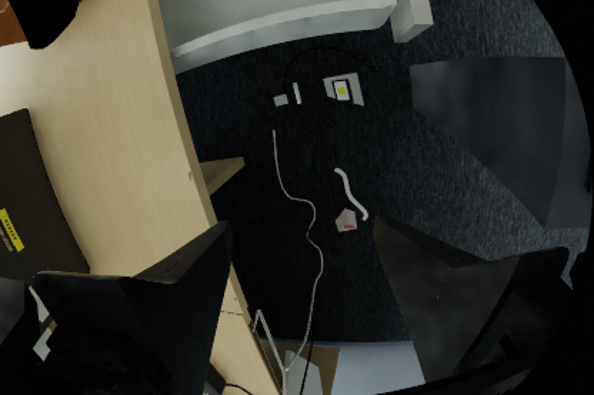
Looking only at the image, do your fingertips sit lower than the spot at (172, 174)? Yes.
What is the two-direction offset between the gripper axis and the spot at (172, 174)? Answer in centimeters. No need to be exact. Left 12 centimeters / down 2 centimeters.
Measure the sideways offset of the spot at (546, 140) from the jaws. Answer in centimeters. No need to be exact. Right 21 centimeters.
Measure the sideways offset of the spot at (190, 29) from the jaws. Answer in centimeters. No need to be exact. Left 13 centimeters.
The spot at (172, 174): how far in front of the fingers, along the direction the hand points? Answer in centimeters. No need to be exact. Approximately 14 centimeters.
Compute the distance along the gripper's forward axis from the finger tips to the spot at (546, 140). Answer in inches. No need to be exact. Approximately 2 inches.
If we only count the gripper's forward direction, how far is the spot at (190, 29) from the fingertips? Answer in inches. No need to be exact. Approximately 11 inches.
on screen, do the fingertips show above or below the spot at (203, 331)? Above.
